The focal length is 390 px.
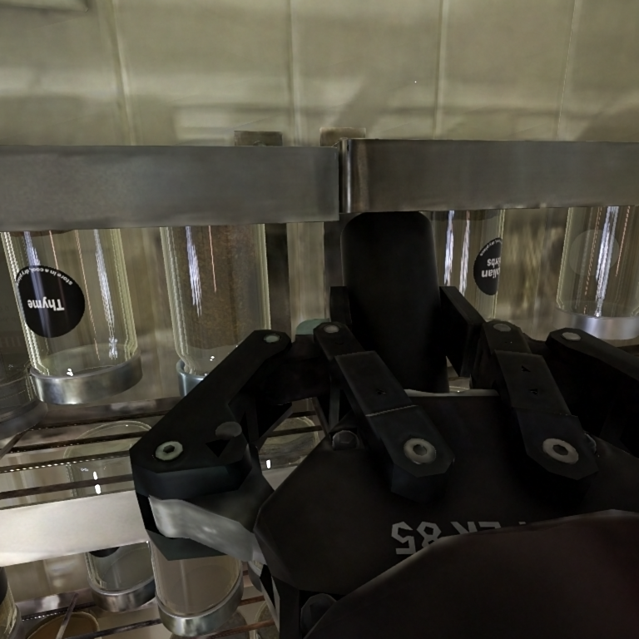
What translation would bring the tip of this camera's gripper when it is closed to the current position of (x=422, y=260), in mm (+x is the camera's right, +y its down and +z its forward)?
(10, -17, -16)

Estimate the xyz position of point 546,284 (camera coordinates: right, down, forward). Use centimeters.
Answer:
(15.5, -2.4, 27.0)

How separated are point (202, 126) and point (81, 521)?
0.613 feet

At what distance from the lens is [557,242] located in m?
0.26

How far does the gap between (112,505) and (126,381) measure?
0.170 feet

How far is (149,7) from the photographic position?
7.30 inches

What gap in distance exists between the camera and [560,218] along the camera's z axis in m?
0.26

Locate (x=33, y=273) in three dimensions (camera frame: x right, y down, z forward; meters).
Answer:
(-0.111, -0.018, 0.153)

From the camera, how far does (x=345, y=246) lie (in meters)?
0.17

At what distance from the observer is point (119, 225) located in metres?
0.13

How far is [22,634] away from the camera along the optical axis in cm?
19.2

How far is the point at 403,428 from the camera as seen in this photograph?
0.08m

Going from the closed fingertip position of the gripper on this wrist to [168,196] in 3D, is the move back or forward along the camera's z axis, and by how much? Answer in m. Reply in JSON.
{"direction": "back", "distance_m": 0.041}

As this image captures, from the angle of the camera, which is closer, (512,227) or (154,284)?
(154,284)

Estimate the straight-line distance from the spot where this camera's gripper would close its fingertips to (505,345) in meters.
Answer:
0.06

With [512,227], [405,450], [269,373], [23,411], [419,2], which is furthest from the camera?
[512,227]

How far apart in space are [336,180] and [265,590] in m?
0.12

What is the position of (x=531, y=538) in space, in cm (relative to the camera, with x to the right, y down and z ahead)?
(2.0, 2.1, 3.7)

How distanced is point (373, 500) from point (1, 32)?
0.807 feet

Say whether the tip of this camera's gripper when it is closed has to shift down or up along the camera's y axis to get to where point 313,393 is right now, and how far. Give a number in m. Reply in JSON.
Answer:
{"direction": "down", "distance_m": 0.029}

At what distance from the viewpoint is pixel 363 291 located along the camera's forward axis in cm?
15.2

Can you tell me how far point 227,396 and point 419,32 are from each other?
0.22 m

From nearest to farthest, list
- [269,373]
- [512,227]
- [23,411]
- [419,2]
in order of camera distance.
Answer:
[269,373], [23,411], [419,2], [512,227]

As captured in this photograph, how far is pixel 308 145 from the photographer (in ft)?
0.71

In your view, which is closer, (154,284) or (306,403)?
(154,284)

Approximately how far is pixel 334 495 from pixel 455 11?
254 millimetres

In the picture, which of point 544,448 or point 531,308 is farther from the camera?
point 531,308
